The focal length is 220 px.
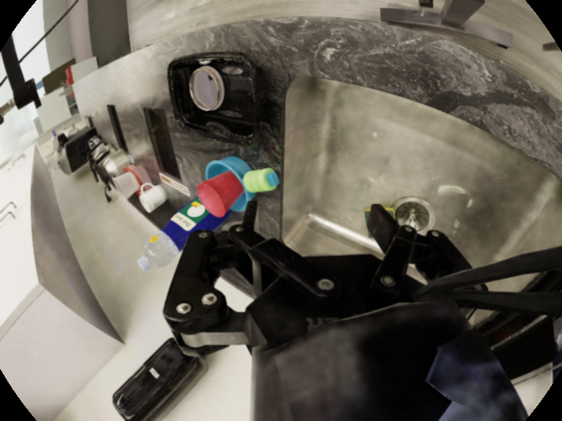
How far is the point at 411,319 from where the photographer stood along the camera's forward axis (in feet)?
0.122

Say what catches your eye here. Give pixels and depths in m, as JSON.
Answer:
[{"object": "black dish", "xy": [222, 129], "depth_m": 0.369}, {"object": "red cup", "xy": [210, 191], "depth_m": 0.449}, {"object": "countertop appliance", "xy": [68, 150], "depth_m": 0.890}]

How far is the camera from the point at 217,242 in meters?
0.113

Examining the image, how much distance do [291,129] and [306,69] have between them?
130mm

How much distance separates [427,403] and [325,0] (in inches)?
51.20

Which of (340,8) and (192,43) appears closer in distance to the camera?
(192,43)

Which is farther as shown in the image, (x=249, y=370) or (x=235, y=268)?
(x=249, y=370)

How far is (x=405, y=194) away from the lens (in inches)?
16.84

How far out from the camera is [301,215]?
1.931 feet

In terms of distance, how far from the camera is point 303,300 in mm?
76

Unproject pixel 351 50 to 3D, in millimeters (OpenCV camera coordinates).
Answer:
(85, -192, 210)

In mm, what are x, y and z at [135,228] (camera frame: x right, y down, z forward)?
(-586, 72, 759)

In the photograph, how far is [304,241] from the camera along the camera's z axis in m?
0.565

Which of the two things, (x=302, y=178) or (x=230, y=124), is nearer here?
(x=230, y=124)

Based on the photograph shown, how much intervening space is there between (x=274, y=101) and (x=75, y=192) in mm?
1395

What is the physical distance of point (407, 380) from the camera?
0.025 meters

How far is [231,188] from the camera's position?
1.344ft

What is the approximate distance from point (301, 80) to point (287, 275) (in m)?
0.338
